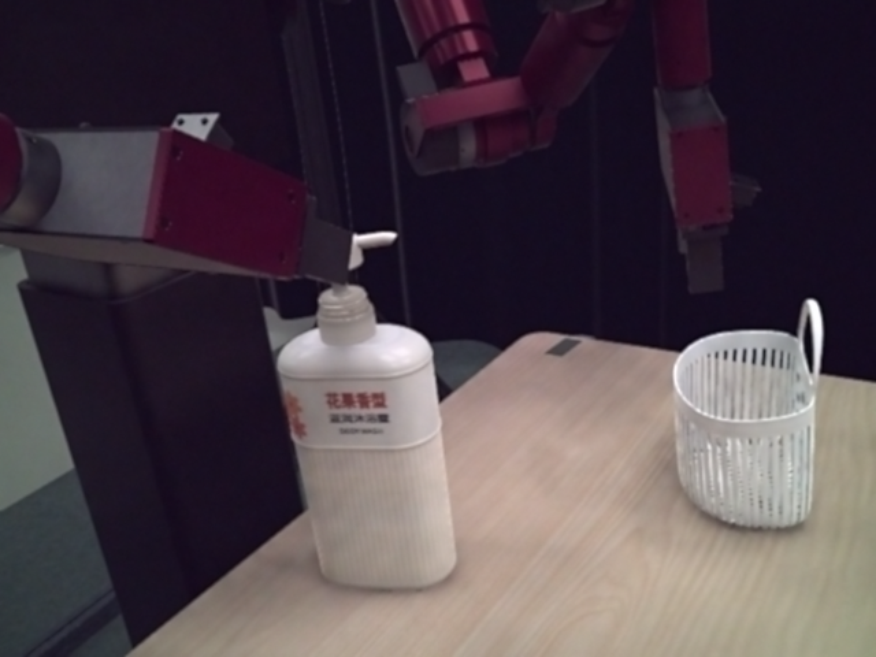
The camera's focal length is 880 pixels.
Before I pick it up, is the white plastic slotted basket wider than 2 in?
yes

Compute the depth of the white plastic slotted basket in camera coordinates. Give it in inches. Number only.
27.0

